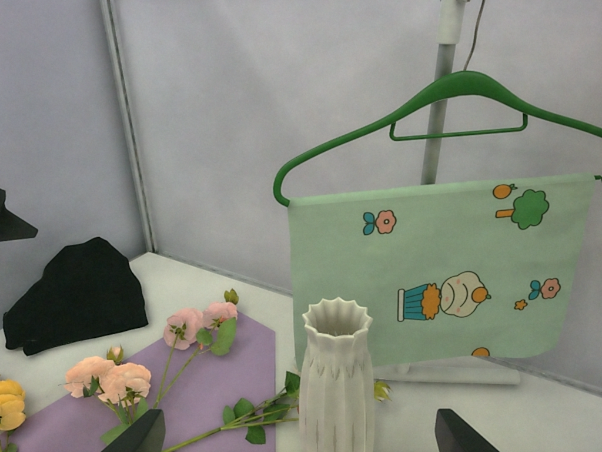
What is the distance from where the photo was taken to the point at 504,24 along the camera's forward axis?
1.793 feet

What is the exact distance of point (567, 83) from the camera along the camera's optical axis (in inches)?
21.13

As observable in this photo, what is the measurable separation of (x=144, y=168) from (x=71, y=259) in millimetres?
282

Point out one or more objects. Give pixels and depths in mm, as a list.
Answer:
- white rose stem (257, 438): 560 mm
- clothes rack (480, 374): 639 mm
- peach rose stem (133, 379): 594 mm
- white ribbed vase (346, 402): 412 mm
- green clothes hanger (505, 97): 425 mm
- pink rose stem (189, 331): 717 mm

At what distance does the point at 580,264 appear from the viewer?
609 millimetres

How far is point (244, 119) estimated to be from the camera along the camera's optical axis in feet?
2.679

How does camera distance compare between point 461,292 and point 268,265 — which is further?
point 268,265

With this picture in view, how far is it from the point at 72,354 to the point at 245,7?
68.4cm

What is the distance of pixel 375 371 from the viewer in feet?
2.136

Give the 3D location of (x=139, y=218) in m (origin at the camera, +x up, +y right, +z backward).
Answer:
(0.019, -0.414, -1.044)

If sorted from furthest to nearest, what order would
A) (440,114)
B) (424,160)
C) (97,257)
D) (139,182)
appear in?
1. (139,182)
2. (97,257)
3. (424,160)
4. (440,114)

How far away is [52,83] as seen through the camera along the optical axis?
2.623ft

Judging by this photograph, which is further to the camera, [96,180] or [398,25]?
[96,180]

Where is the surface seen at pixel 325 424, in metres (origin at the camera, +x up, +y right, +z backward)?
(-0.205, 0.025, -0.423)

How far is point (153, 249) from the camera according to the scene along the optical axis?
43.25 inches

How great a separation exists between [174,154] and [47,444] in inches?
24.05

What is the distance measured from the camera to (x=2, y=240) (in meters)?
0.440

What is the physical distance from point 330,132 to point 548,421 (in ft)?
1.836
